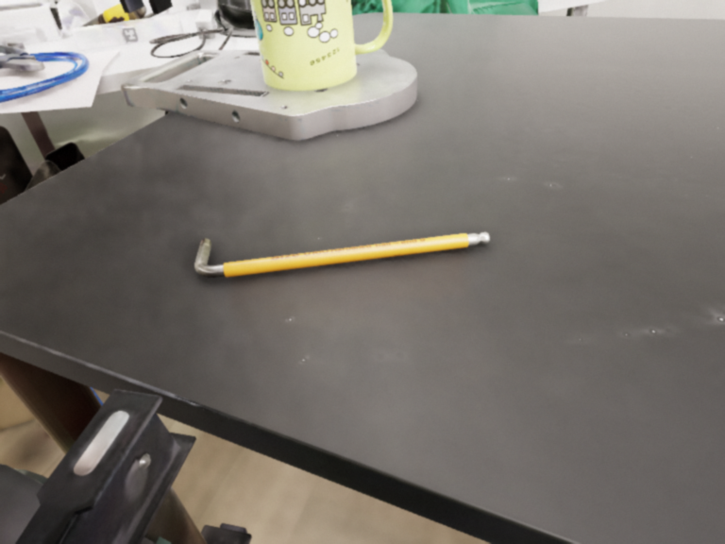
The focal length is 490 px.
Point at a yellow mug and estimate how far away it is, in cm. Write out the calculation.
Pixel: (323, 59)
Opposite edges: (258, 45), (383, 45)
Size in pixels = 383 − 258 = 125 px
Real size ≈ 11.1 cm
Distance from the camera = focal length × real size ÷ size in pixels = 490 × 11.1 ÷ 125 = 43.5 cm
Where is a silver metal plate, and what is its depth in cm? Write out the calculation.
Pixel: (191, 79)
Opposite edges: (123, 96), (416, 94)
Size in pixels = √((416 − 123)² + (96 − 94)²) = 293 px
Real size ≈ 28.3 cm
Distance from the camera = focal length × real size ÷ size in pixels = 490 × 28.3 ÷ 293 = 47.3 cm
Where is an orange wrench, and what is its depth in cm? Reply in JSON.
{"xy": [234, 266], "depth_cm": 25.2}
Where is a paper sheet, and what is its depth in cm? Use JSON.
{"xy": [85, 94], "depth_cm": 61.7}
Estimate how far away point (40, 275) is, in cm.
27.0
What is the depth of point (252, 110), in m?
0.40
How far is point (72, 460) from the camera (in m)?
0.12
